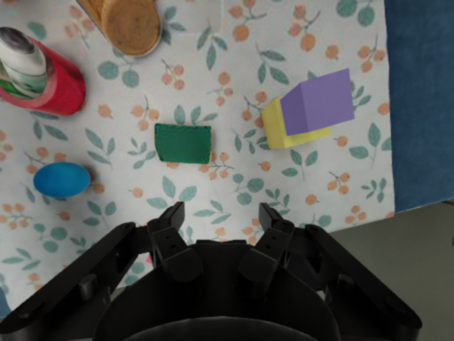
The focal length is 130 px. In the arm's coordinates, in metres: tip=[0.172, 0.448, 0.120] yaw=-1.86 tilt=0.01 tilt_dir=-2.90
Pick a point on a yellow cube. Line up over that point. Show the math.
Yellow cube: pixel (275, 110)
Spot straight below the gripper: (222, 180)
Error right in the image ≈ 0.073 m
Error up in the image ≈ 0.122 m
Image right, in the arm's axes = (cos(yaw), sin(yaw)) = (cos(-1.86), sin(-1.86)) = (-0.285, -0.958)
Image up, in the arm's axes = (-sin(yaw), cos(yaw)) = (0.958, -0.285)
Move = error right × image right + error up × image up = 0.073 × (-0.285, -0.958) + 0.122 × (0.958, -0.285) = (0.096, -0.105) m
Goal = tip + move = (0.172, 0.448) + (0.096, -0.105) = (0.268, 0.343) m
Length of the move = √(0.096² + (-0.105)²) = 0.142 m
Lined up before the move (within 0.02 m)? 0.142 ≥ 0.02, so no
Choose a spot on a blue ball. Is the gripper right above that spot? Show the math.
Blue ball: pixel (54, 180)
Spot straight below the gripper: (222, 180)
Error right in the image ≈ -0.263 m
Error up in the image ≈ 0.009 m
Image right, in the arm's axes = (cos(yaw), sin(yaw)) = (cos(-1.86), sin(-1.86)) = (-0.285, -0.958)
Image up, in the arm's axes = (-sin(yaw), cos(yaw)) = (0.958, -0.285)
Move = error right × image right + error up × image up = -0.263 × (-0.285, -0.958) + 0.009 × (0.958, -0.285) = (0.084, 0.249) m
Goal = tip + move = (0.172, 0.448) + (0.084, 0.249) = (0.256, 0.697) m
Length of the move = √(0.084² + 0.249²) = 0.263 m
Lined up (within 0.02 m)? 0.263 ≥ 0.02, so no
